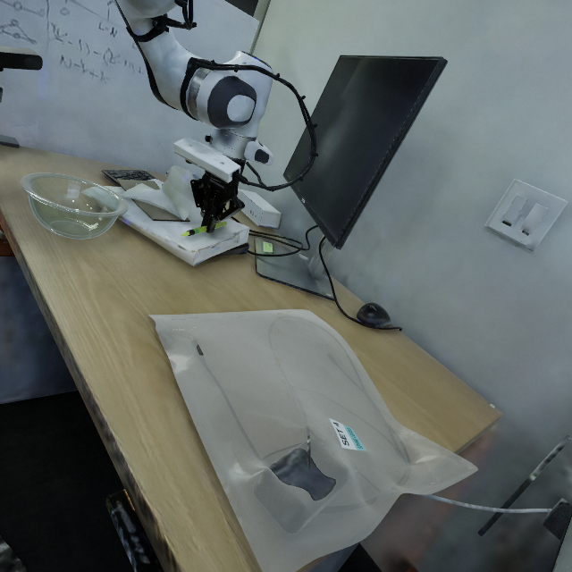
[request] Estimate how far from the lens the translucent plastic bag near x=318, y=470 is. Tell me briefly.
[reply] About 464 millimetres.
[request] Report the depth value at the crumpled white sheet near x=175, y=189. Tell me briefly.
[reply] It's about 966 millimetres away.
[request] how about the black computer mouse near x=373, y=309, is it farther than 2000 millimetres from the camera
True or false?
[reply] False.
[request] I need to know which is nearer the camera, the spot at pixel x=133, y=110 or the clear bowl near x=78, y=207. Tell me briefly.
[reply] Going with the clear bowl near x=78, y=207.
